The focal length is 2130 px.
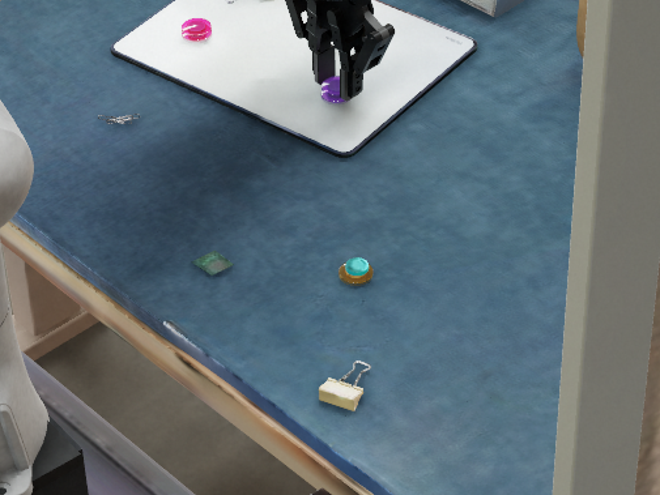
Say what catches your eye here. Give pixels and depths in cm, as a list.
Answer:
- pale yellow binder clip (343,392): 175.3 cm

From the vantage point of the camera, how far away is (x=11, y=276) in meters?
2.84

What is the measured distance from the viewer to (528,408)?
1753 mm

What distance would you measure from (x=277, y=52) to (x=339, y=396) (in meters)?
0.50

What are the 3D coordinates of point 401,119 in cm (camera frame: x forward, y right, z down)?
(204.9, 6.9, -12.3)

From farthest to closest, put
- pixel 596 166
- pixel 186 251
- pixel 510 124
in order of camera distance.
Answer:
pixel 510 124 > pixel 186 251 > pixel 596 166

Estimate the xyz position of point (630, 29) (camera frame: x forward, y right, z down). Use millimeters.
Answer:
(695, 98, -71)

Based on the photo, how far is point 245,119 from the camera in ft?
6.74

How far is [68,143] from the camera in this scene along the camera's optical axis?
2.03 meters

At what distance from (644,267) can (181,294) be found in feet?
3.68

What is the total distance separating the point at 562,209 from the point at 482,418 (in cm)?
27.8

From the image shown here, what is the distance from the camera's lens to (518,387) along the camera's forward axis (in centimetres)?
177.2

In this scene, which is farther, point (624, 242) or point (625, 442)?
point (625, 442)

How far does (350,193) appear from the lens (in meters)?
1.97

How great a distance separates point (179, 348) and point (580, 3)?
526 mm

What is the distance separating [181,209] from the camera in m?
1.95

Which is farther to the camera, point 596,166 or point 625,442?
point 625,442

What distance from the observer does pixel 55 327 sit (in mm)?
2892
